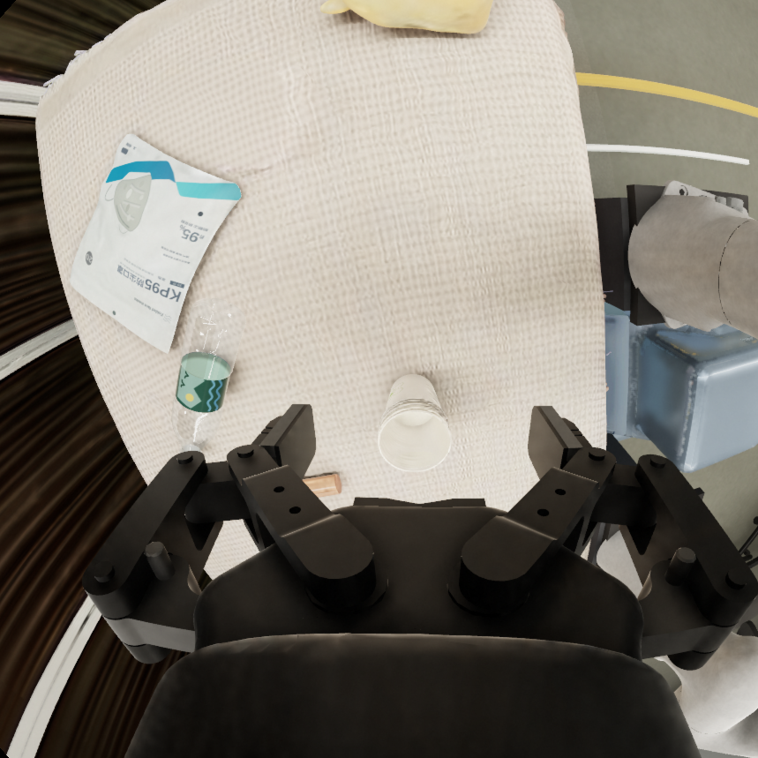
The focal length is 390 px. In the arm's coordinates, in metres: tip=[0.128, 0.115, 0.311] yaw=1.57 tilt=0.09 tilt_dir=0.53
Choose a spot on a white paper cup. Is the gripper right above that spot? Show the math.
White paper cup: at (408, 390)
Going straight down, the gripper lands at: (412, 292)
Error right in the image ≈ -0.005 m
Error up in the image ≈ -0.091 m
Image right, in the arm's axes = (cos(yaw), sin(yaw)) = (cos(1.57), sin(1.57)) = (0.001, 1.000)
Image up, in the arm's axes = (-sin(yaw), cos(yaw)) = (-1.000, 0.001)
Move = error right × image right + error up × image up = -0.005 × (0.001, 1.000) + (-0.091) × (-1.000, 0.001) = (0.091, -0.005) m
Target = tip + move = (0.128, 0.115) + (0.091, -0.005) = (0.219, 0.110) m
Distance to move = √(0.091² + (-0.005)²) = 0.091 m
Lined up (within 0.02 m)? 0.091 ≥ 0.02, so no
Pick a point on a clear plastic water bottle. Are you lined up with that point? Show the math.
Clear plastic water bottle: at (193, 391)
Going straight down, the gripper lands at: (412, 292)
Error right in the image ≈ -0.244 m
Error up in the image ≈ -0.085 m
Image right, in the arm's axes = (cos(yaw), sin(yaw)) = (cos(1.57), sin(1.57)) = (0.001, 1.000)
Image up, in the arm's axes = (-sin(yaw), cos(yaw)) = (-1.000, 0.001)
Move = error right × image right + error up × image up = -0.244 × (0.001, 1.000) + (-0.085) × (-1.000, 0.001) = (0.085, -0.244) m
Target = tip + move = (0.128, 0.115) + (0.085, -0.244) = (0.213, -0.129) m
Distance to move = √(0.085² + (-0.244)²) = 0.258 m
Lined up (within 0.02 m)? 0.258 ≥ 0.02, so no
